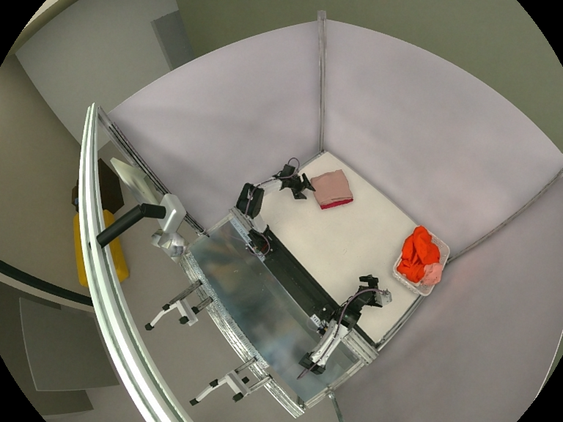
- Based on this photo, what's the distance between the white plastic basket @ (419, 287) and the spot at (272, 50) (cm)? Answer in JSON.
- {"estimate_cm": 142.8}
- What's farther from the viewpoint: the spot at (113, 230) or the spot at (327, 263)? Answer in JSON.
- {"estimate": "spot at (327, 263)"}
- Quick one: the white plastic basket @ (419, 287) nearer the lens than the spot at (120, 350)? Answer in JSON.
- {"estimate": false}
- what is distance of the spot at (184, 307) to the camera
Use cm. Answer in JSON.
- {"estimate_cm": 99.4}
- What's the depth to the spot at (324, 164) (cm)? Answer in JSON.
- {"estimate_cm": 149.4}
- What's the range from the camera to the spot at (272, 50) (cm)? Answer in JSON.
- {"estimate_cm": 79.6}
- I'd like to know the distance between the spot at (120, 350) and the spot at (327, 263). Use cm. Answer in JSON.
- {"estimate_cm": 110.3}
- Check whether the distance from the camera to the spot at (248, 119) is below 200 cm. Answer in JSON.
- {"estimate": true}
